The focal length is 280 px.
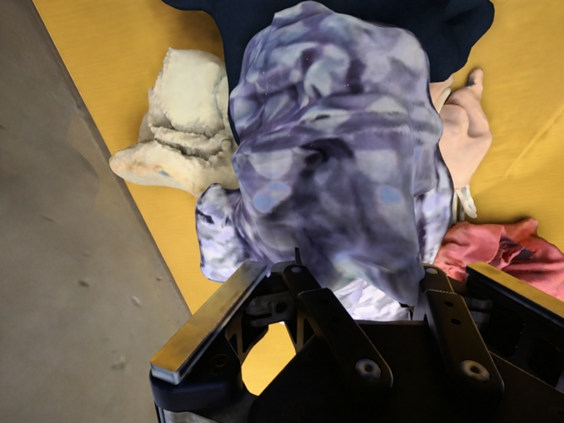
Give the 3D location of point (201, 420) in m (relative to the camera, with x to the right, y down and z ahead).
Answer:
(-0.020, 0.053, 0.071)

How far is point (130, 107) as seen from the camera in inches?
11.16

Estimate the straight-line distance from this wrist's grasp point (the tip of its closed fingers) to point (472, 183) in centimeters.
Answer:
22.9

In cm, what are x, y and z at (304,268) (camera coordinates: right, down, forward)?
(1.0, 2.5, 12.3)

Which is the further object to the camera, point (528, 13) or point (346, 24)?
point (528, 13)

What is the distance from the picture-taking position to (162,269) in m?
0.39

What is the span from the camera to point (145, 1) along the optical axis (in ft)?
0.78

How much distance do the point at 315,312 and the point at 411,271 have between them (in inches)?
2.12

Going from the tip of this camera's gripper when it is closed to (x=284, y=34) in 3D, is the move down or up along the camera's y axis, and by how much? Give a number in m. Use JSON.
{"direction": "up", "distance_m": 0.100}

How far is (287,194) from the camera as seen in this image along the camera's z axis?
0.14 metres

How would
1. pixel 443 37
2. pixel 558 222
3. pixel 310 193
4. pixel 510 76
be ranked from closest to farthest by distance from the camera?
pixel 310 193
pixel 443 37
pixel 510 76
pixel 558 222

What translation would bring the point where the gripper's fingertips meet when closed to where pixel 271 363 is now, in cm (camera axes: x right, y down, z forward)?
(-5.6, 25.5, 34.2)

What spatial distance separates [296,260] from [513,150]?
0.947 feet

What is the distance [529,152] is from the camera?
0.941ft

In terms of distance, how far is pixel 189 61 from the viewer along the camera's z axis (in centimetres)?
21.5

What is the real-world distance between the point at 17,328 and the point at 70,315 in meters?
0.04

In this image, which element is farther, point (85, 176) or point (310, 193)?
point (85, 176)

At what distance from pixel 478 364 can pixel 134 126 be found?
32.9cm

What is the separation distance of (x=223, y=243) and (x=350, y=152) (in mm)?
123

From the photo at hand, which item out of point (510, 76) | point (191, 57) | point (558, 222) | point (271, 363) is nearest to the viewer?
point (191, 57)

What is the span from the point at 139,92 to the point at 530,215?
450 millimetres

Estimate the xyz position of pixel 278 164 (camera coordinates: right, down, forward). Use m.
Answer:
(-0.002, -0.022, 0.130)

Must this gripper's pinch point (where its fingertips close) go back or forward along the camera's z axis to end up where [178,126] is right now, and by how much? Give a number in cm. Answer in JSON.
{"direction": "forward", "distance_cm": 6.2}

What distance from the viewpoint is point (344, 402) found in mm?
67

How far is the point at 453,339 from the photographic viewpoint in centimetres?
7.8

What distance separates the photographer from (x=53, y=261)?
0.24m

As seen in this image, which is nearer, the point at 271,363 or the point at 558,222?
the point at 558,222
